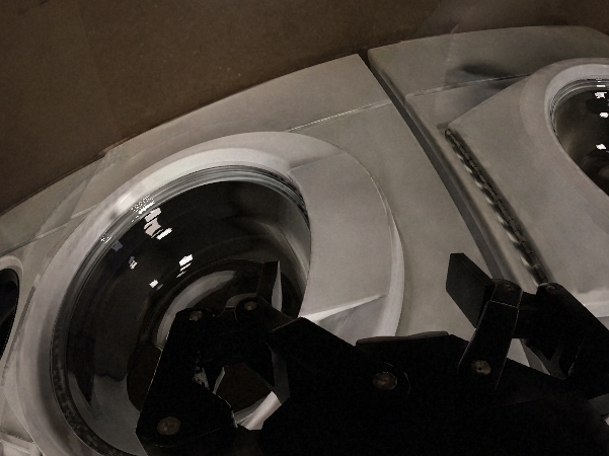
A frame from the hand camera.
Comparing the spot at 523,133 and the spot at 257,182, the more distant object is the spot at 257,182.
Seen from the camera, of the spot at 104,251 and the spot at 515,175 the further one is the spot at 104,251.
Between the spot at 59,388 and the spot at 68,268, the one closer to the camera is the spot at 59,388.
From where the picture was taken, the spot at 298,176 is about 33.8 cm away.
Measured point to point, the spot at 257,182 and the spot at 68,268 are 33.1 cm apart.
